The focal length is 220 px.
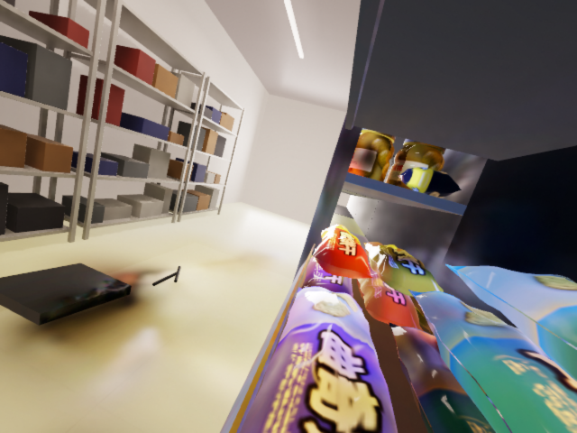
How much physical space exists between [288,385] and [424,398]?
0.116 meters

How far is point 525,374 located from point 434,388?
0.190 ft

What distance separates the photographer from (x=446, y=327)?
0.541 feet

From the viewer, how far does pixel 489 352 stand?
132 millimetres

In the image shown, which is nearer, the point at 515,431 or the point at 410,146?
the point at 515,431

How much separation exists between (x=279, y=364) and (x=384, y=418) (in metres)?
0.052

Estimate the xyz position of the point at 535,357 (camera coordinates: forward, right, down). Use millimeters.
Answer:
(123, 138, 79)

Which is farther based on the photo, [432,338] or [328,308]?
[432,338]

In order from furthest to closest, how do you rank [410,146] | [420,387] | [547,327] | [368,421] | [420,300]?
[410,146] > [420,300] > [420,387] > [547,327] > [368,421]

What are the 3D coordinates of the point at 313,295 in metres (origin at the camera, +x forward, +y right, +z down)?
(0.200, 0.022, 0.071)

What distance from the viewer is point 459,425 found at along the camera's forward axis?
13.0 centimetres

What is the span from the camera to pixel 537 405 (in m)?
0.100

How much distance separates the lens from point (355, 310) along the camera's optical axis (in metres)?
0.194

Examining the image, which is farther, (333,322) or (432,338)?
(432,338)

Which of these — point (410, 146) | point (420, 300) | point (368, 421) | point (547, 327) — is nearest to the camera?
point (368, 421)

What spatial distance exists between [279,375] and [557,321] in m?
0.142

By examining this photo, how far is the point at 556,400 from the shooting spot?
0.328 ft

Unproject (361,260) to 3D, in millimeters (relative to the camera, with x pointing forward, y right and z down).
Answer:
(263, 87, 52)

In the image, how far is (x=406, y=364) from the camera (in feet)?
0.614

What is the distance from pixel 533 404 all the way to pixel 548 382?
0.059 ft

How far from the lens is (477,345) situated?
0.455ft

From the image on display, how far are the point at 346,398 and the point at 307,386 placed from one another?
1.8 centimetres

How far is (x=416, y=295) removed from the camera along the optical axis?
0.224 meters
